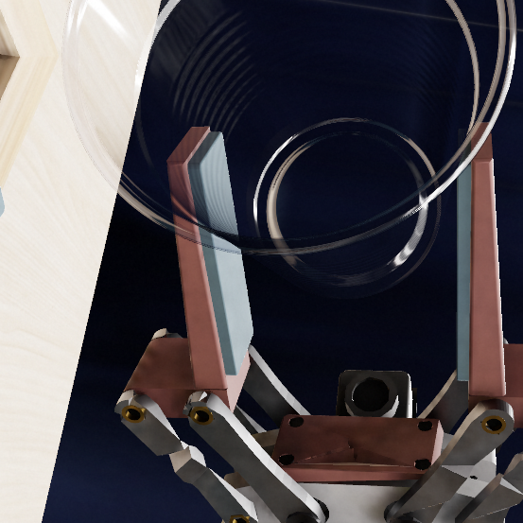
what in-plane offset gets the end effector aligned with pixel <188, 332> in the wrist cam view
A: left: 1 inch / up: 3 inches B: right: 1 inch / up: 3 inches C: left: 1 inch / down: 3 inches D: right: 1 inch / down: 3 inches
C: left: 1 inch / down: 3 inches

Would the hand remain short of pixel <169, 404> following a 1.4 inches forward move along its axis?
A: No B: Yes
B: Yes

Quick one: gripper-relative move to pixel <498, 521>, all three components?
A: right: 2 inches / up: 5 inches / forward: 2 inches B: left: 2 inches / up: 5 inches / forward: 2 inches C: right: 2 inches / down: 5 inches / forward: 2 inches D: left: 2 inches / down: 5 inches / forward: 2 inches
C: right: 2 inches / down: 5 inches / forward: 2 inches

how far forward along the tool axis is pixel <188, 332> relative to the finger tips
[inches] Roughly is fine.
3 inches

